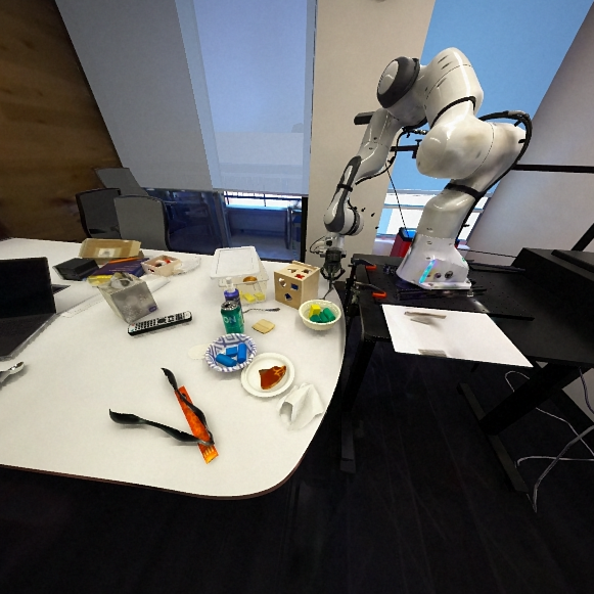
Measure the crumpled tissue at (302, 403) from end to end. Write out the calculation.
Actual span ≈ 10.9 cm
Opposite edges: (280, 415), (318, 396)
Span in the image = √((318 - 280)² + (415 - 396)²) = 42 px
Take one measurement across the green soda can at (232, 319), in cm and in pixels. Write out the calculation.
Actual span ≈ 11.1 cm
Opposite edges: (228, 300), (235, 333)
Span in the image = √((235 - 228)² + (333 - 300)²) = 34 px
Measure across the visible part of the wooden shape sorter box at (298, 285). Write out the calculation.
Actual span ≈ 19.2 cm
Opposite edges: (274, 285), (318, 285)
Span in the image = 318 - 274 = 44 px
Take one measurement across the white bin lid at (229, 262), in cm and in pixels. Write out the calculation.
Actual span ≈ 20.0 cm
Opposite edges: (211, 264), (257, 260)
Span in the image = √((257 - 211)² + (264 - 260)²) = 46 px
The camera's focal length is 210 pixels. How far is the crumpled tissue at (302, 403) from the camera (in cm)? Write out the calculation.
Distance from the camera = focal length × actual span / span in the image = 210 × 10.9 / 42 = 54.5 cm
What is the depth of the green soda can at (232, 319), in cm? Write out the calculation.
Distance from the camera = focal length × actual span / span in the image = 210 × 11.1 / 34 = 68.6 cm
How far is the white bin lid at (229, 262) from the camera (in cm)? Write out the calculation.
Distance from the camera = focal length × actual span / span in the image = 210 × 20.0 / 46 = 91.3 cm
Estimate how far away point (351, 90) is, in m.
1.490
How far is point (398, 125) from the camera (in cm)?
69.7
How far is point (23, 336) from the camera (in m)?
0.697
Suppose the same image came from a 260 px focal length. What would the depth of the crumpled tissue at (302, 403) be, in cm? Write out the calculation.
Distance from the camera = focal length × actual span / span in the image = 260 × 10.9 / 42 = 67.5 cm
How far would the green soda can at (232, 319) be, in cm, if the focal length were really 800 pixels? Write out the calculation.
Distance from the camera = focal length × actual span / span in the image = 800 × 11.1 / 34 = 261.2 cm
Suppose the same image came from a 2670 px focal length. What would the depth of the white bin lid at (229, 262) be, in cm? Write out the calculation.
Distance from the camera = focal length × actual span / span in the image = 2670 × 20.0 / 46 = 1160.9 cm
